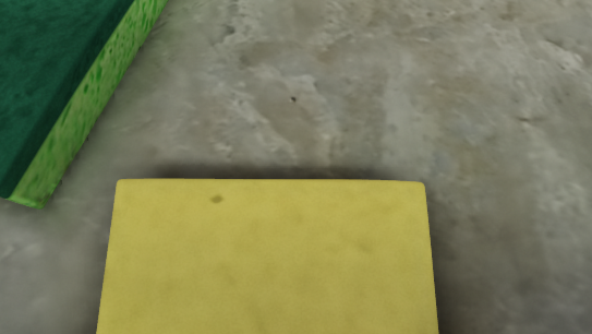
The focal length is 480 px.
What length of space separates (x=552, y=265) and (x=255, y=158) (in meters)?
0.083

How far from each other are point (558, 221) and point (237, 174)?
3.45 inches

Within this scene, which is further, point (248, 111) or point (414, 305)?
point (248, 111)

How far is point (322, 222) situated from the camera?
0.104 metres

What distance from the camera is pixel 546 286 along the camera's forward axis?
0.394 feet

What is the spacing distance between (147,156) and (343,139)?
54mm

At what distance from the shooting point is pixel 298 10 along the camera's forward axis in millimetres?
152

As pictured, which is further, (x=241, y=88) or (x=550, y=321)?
(x=241, y=88)

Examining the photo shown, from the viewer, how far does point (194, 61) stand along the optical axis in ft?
0.472

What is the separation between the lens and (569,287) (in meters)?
0.120

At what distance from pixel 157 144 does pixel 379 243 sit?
0.223ft

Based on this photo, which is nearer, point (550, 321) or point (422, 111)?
point (550, 321)

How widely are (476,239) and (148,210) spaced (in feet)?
0.270

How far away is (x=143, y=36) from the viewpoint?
0.473 ft

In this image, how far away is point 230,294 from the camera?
98 mm

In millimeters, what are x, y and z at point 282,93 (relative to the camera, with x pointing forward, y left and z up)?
(140, 4, 21)

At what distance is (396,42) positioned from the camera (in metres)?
0.148

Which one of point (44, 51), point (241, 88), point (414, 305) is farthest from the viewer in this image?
point (241, 88)

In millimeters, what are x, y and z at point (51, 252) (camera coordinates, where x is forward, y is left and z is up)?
(122, 61, -21)

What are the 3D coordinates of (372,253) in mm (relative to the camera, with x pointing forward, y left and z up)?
(102, -16, -19)

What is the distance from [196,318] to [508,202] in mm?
86

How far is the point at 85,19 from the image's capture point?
12.4 cm

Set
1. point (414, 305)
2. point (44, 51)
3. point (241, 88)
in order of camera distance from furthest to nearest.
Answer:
point (241, 88)
point (44, 51)
point (414, 305)
